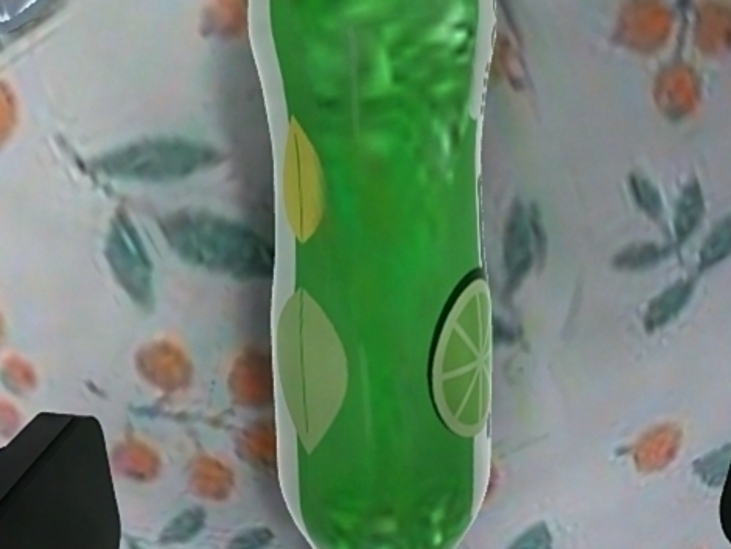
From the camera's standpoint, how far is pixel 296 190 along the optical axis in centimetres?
14.1

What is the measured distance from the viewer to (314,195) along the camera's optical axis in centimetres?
13.7

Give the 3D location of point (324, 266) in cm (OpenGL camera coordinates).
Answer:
(-0.9, 0.2, -14.0)

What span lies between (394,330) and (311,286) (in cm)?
2.2

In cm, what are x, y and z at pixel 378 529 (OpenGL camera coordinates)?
(0.4, -6.6, -14.9)

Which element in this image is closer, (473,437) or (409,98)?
(409,98)

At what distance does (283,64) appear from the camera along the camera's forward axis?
131mm

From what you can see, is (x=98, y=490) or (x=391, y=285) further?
(x=391, y=285)

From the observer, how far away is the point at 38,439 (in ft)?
0.20

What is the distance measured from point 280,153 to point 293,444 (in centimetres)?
7.4

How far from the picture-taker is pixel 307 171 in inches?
5.41

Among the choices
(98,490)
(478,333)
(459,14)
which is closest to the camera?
(98,490)

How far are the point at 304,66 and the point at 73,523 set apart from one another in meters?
0.10

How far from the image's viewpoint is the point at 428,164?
13.4 cm

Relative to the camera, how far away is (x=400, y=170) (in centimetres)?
13.2

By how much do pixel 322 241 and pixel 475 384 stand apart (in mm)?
53

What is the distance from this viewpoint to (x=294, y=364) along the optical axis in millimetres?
149
